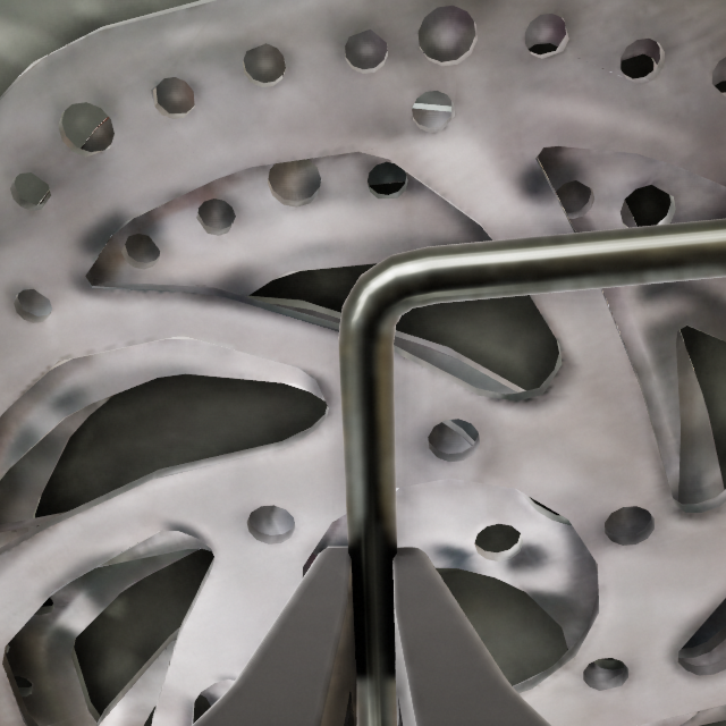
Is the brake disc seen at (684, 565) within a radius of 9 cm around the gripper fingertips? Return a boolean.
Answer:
True
